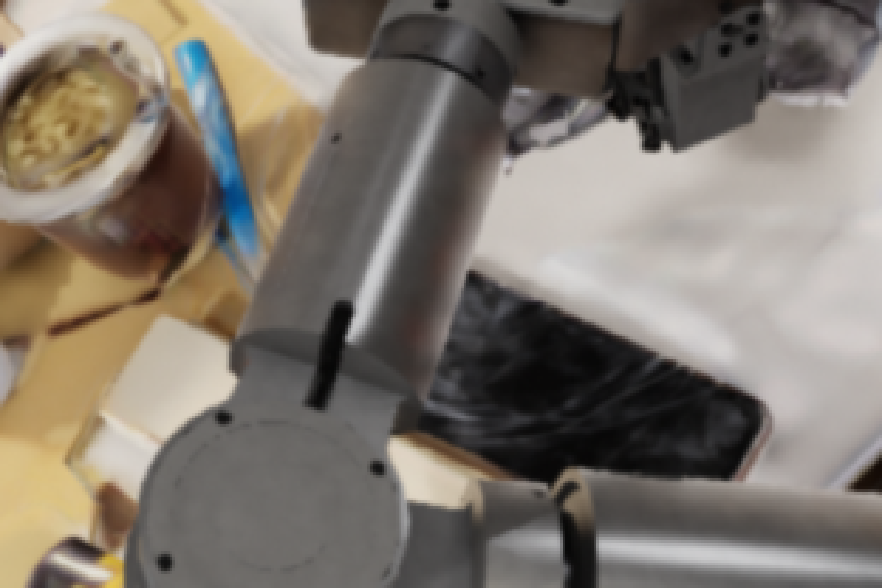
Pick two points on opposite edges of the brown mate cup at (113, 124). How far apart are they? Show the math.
True span: about 9.3 cm
Edges: (53, 242), (156, 42)
Span in the image = sqrt((156 - 53)^2 + (242 - 42)^2) = 225 px
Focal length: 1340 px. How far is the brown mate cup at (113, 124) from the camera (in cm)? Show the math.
Depth = focal length * true span / span in the image = 1340 * 9.3 / 225 = 55.4 cm
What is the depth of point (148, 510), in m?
0.30
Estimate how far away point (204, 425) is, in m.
0.32
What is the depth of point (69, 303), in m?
0.64
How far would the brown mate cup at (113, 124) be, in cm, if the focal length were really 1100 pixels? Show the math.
Depth = focal length * true span / span in the image = 1100 * 9.3 / 225 = 45.5 cm
